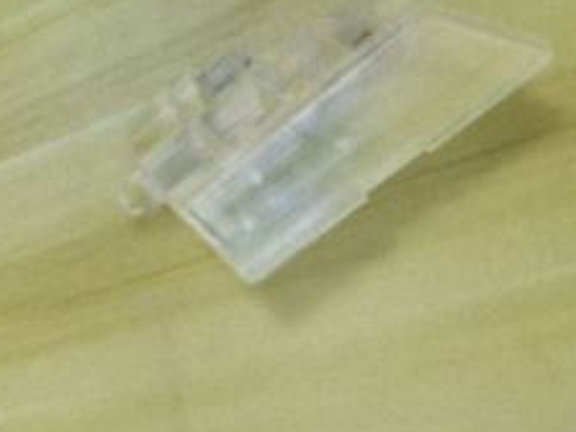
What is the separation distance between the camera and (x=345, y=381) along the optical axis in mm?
239

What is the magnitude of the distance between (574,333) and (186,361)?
14.2 centimetres

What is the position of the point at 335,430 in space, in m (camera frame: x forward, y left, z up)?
(0.229, -0.017, -0.079)

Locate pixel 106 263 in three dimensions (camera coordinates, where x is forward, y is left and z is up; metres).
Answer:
(0.303, 0.092, -0.024)

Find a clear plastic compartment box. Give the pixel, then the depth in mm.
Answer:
[412, 65], 285 mm

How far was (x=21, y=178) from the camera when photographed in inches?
14.10

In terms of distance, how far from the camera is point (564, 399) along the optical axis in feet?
0.72

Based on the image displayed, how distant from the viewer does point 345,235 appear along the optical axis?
0.28 m

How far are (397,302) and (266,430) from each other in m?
0.07

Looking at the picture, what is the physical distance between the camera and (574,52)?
30.2cm

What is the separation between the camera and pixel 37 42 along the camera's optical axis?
436 mm

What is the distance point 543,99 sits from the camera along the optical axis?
0.959 ft

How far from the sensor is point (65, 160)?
1.167 feet
